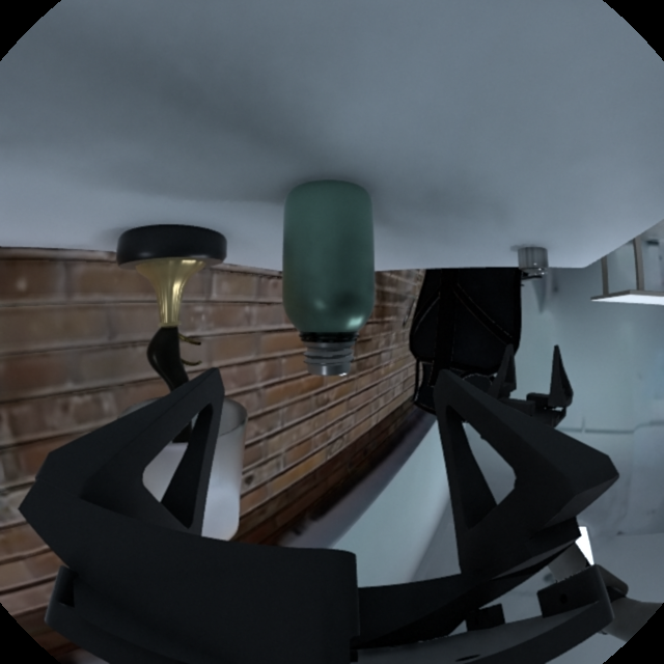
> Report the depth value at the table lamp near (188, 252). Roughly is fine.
10 inches
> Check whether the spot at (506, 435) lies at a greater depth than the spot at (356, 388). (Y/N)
N
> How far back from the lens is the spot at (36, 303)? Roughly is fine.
10 inches
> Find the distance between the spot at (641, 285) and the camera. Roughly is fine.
33 inches
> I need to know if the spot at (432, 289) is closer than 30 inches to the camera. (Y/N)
N
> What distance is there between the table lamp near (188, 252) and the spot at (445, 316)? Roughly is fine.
31 inches
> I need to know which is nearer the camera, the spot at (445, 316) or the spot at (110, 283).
the spot at (110, 283)
